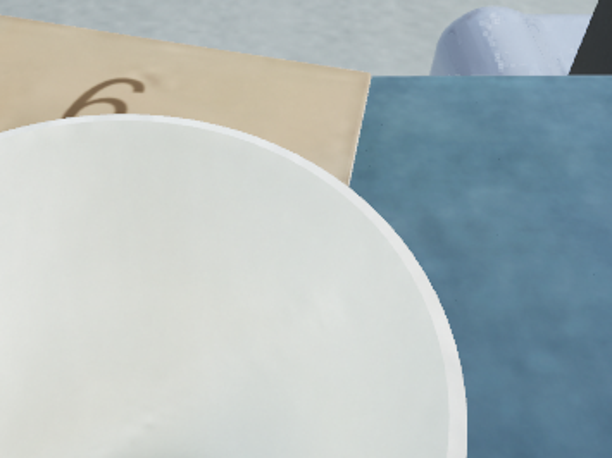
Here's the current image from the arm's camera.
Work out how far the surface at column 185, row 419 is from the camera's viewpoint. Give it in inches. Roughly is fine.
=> 6 inches.
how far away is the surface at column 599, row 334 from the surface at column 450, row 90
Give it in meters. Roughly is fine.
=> 0.10 meters.
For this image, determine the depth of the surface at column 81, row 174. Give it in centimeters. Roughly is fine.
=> 11 centimeters.
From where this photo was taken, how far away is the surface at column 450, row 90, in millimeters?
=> 296 millimeters.
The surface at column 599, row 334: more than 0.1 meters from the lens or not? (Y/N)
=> Y.
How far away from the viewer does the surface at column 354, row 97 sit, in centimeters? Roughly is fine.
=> 20 centimeters.
